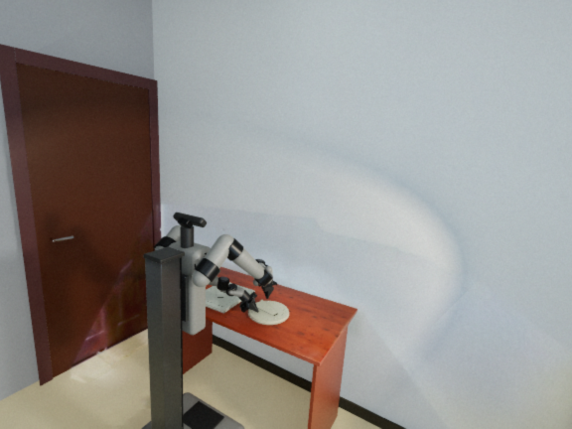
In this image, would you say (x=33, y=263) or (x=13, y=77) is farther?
(x=33, y=263)

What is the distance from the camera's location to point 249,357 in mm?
2503

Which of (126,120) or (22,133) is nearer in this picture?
(22,133)

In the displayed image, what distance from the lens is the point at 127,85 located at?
7.644 feet

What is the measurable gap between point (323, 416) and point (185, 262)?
1198 millimetres

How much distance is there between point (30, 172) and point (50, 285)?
2.487ft

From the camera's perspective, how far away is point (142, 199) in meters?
2.595

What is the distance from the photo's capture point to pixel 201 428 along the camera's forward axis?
5.499 ft

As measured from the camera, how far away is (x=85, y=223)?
2.240 m

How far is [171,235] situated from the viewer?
153.9cm

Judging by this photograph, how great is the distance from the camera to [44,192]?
1.987m

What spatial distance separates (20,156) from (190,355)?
1.707 meters

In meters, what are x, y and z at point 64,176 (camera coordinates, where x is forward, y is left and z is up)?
(2.068, 1.458, 0.251)

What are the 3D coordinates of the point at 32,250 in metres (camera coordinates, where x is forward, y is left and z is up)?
(1.972, 1.589, -0.227)

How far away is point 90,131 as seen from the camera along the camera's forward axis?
7.099 ft

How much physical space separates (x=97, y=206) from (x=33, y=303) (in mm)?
732

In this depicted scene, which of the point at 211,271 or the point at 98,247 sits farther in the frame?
the point at 98,247

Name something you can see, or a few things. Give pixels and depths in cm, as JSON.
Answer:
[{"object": "beige round backing board", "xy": [267, 311], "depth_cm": 180.3}]
